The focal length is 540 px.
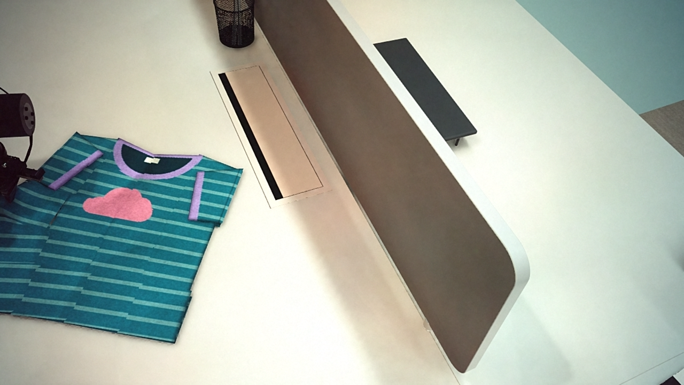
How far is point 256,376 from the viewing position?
78.4 centimetres

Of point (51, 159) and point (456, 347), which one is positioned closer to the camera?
point (456, 347)

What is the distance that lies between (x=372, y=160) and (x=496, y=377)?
1.229 ft

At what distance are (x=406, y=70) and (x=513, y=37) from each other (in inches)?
14.69

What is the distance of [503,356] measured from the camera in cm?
83.3

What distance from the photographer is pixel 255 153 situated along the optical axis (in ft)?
3.456

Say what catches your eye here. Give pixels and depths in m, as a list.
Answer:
- black mesh pen holder (247, 34): 1.234 m
- cable hatch lid (267, 131): 1.090 m

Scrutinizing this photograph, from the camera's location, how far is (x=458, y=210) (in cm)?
61.7

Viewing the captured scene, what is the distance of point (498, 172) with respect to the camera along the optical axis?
1.072 m

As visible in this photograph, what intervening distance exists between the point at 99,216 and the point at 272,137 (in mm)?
351

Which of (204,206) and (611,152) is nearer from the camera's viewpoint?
(204,206)

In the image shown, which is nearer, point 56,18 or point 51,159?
point 51,159

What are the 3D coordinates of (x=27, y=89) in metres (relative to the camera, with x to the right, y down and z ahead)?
(-0.644, -0.211, 1.113)

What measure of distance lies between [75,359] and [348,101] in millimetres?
551

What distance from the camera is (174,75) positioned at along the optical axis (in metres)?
1.177

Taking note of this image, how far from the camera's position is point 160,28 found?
50.19 inches

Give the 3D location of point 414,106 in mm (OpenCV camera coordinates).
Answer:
(89, -105, 665)

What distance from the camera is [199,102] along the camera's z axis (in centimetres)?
112.9
